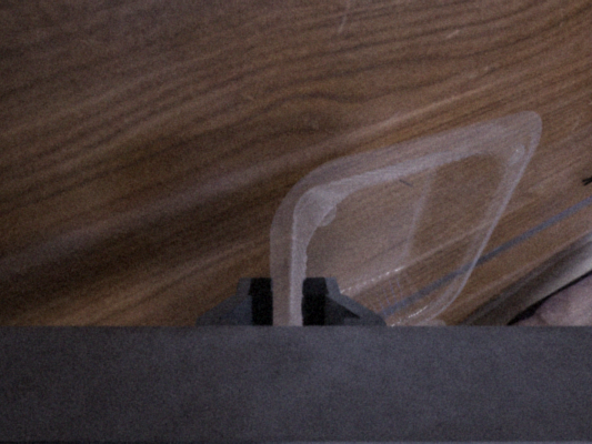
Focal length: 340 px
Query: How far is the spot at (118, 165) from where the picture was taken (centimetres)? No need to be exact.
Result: 16
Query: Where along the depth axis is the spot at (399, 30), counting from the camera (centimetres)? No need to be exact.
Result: 20
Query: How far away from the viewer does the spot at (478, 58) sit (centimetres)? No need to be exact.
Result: 24
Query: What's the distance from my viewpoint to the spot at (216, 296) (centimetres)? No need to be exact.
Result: 25
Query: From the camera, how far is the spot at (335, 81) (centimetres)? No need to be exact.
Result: 19
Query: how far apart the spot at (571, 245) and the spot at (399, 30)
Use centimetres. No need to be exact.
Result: 59
